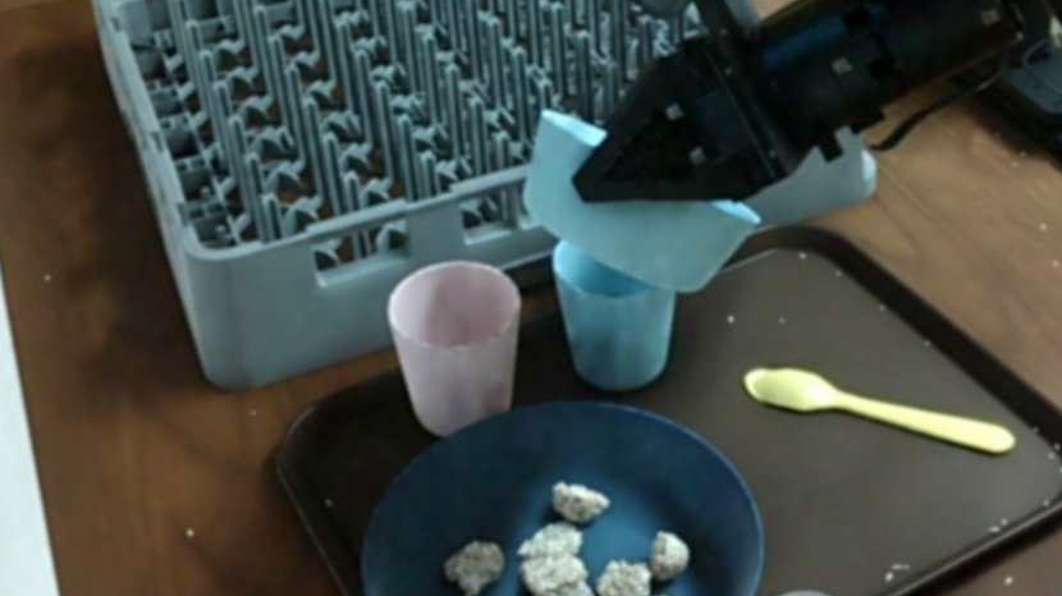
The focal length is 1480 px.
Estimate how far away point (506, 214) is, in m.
1.03
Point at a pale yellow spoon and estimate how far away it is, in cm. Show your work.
Location: (804, 392)
Edge pixels: (746, 378), (1012, 438)
Apparent size = sqrt((1012 - 746)^2 + (438 - 378)^2) = 273 px
Actual size ≈ 16.1 cm
Depth = focal length * actual size / apparent size = 1480 * 16.1 / 273 = 87.3 cm
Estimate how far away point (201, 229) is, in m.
1.06
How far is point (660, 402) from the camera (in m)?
0.90
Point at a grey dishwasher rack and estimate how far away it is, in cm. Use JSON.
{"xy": [337, 316], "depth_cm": 93.4}
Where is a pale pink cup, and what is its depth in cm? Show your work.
Location: (440, 365)
Edge pixels: (402, 362), (518, 329)
Apparent size = sqrt((518 - 402)^2 + (362 - 329)^2) = 121 px
Actual size ≈ 6.9 cm
Depth = focal length * actual size / apparent size = 1480 * 6.9 / 121 = 84.4 cm
